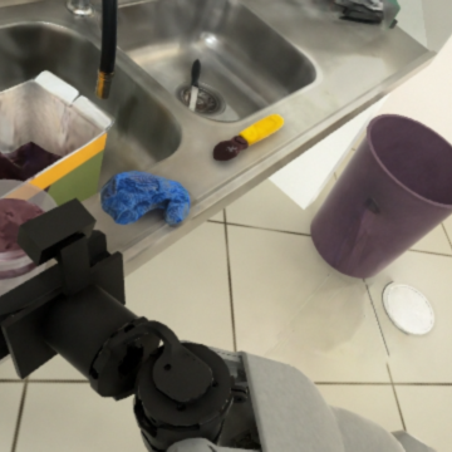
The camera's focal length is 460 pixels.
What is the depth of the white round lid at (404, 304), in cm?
175.9
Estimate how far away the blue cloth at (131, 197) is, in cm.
60.0
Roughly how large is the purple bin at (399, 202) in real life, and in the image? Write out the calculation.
Physical span ≈ 63.8 cm
Opposite edges: (313, 243), (447, 140)
Span in the image = √((447 − 313)² + (243 − 140)²) = 169 px
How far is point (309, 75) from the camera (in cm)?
107.2
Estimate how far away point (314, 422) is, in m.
0.383
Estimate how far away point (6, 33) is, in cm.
75.4
